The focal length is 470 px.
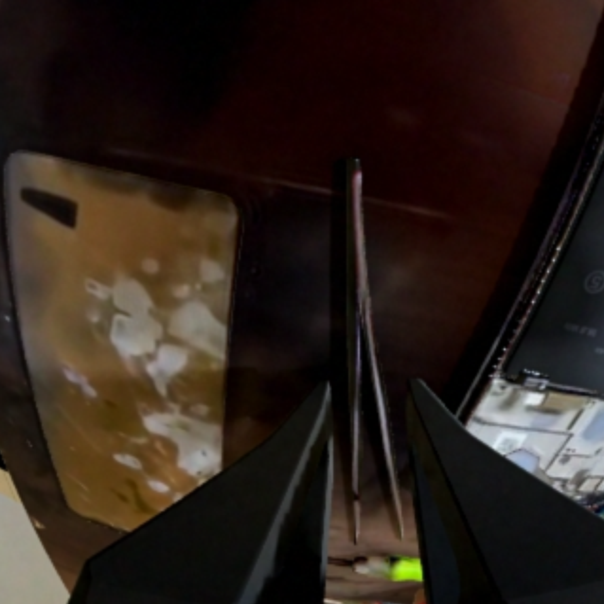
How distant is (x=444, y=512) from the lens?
0.063 meters

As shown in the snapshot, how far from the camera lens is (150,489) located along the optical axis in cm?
17.1

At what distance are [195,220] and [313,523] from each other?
7.4cm

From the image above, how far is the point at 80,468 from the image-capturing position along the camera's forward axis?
172mm

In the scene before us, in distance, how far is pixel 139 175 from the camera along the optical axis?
4.35 inches

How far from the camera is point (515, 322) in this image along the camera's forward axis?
0.361ft

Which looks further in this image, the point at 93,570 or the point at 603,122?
the point at 603,122

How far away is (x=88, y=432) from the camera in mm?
159

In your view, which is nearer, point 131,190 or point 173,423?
point 131,190

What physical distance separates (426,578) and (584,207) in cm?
8.9

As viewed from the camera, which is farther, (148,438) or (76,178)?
(148,438)

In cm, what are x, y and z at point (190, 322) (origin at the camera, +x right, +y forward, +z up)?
(-3.0, 12.7, -0.6)

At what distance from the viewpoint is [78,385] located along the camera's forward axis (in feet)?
0.483

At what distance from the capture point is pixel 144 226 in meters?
0.115

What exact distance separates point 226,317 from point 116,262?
1.30 inches

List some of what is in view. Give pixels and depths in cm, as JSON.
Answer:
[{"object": "metal tweezers", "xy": [355, 290], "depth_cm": 11.4}, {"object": "golden-brown rectangular panel", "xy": [103, 241], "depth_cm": 11.9}]

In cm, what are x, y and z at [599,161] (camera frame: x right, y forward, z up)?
(6.7, 8.9, 3.1)

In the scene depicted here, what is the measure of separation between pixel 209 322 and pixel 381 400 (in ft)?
0.169
